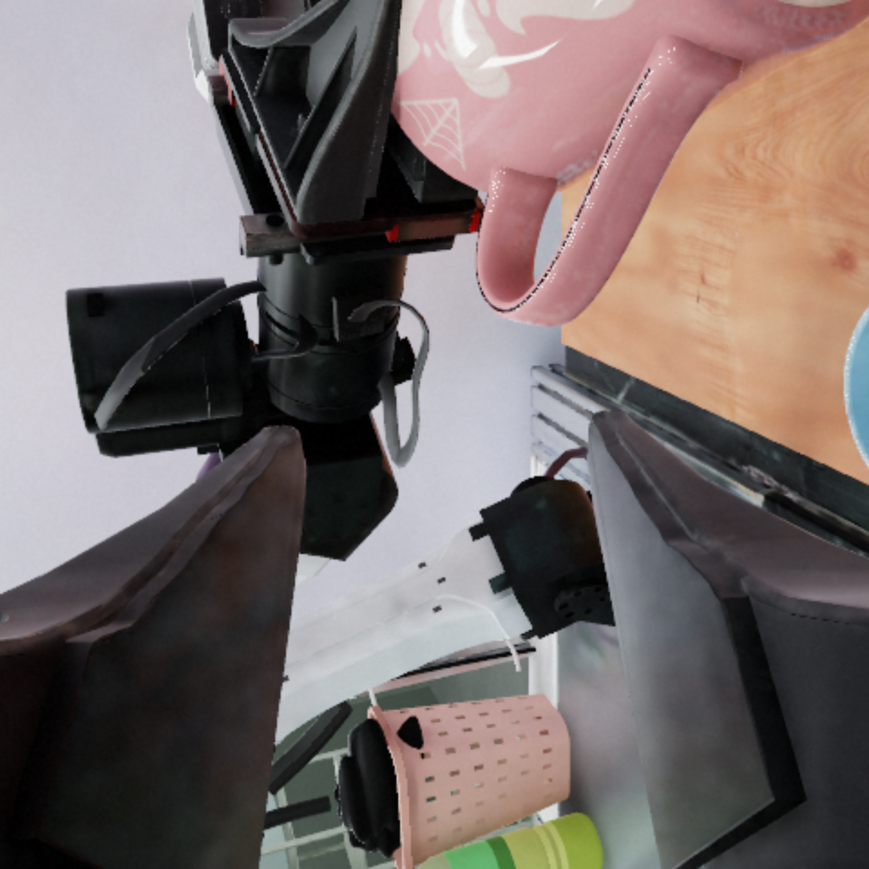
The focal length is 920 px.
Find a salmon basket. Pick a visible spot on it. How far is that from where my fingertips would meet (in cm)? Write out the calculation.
Where the fingertips would meet: pixel (446, 408), depth ~ 14.6 cm
Salmon basket: pixel (460, 728), depth ~ 90.1 cm
Forward = object depth - fingertip depth = 90.1 - 14.6 = 75.5 cm
Right of the fingertips ~ -0.9 cm
Down from the fingertips ~ 29.3 cm
Distance = sqrt(forward**2 + right**2 + down**2) = sqrt(75.5**2 + (-0.9)**2 + 29.3**2) = 81.0 cm
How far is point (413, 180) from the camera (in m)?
0.276
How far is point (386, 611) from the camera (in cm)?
55.4
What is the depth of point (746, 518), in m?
0.097
